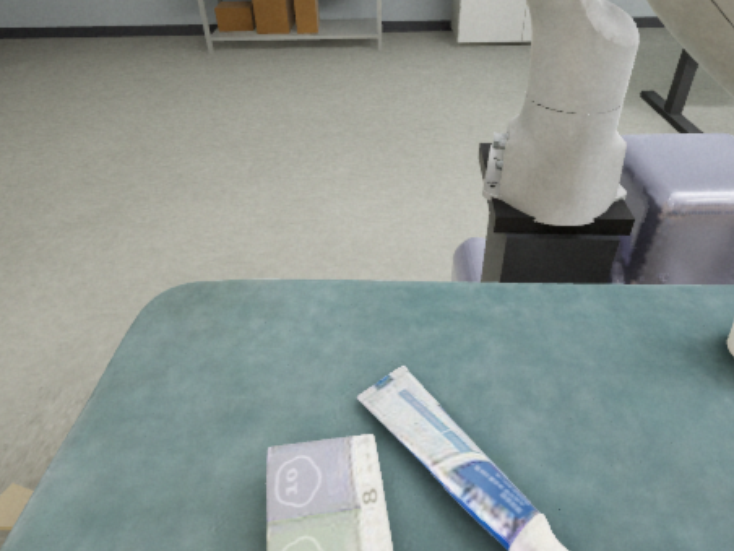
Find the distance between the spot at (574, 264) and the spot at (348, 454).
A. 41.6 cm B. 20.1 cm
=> A. 41.6 cm
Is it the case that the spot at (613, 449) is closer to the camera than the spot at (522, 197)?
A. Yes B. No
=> A. Yes
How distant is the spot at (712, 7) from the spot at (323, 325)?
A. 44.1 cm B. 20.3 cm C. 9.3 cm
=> A. 44.1 cm
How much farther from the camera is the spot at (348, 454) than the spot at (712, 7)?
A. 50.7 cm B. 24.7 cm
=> B. 24.7 cm
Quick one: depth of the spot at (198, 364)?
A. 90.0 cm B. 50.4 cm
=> B. 50.4 cm
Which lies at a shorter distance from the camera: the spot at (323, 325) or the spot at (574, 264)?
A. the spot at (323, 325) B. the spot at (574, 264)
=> A. the spot at (323, 325)
